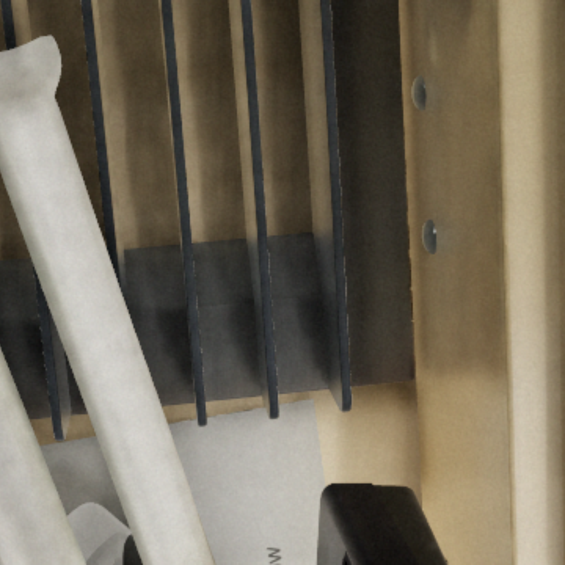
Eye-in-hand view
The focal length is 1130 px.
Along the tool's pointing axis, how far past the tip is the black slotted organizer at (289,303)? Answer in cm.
11.7
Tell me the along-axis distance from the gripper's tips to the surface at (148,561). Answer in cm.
8.4
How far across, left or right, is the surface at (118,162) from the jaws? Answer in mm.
left: 40
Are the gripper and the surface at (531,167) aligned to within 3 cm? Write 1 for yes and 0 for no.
0
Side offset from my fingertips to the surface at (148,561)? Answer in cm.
left: 3.3
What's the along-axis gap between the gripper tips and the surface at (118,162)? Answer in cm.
12.7
